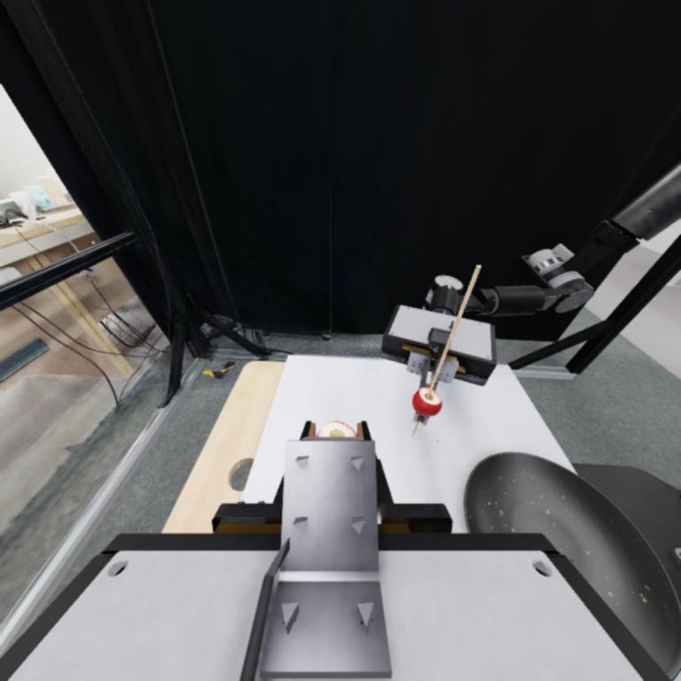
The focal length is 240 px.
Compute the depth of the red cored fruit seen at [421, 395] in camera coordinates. Its depth is about 25.1 cm.
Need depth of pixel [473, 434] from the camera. Approximately 41.5 cm.
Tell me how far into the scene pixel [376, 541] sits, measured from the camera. That's 6.8 cm.
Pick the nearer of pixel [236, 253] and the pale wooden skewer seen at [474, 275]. Going with the pale wooden skewer seen at [474, 275].
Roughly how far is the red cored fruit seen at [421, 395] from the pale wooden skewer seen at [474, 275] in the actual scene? Best guess: 13.5 cm.
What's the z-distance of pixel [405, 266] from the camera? Its depth is about 129.2 cm.
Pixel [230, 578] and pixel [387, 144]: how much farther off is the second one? Just about 88.8 cm.
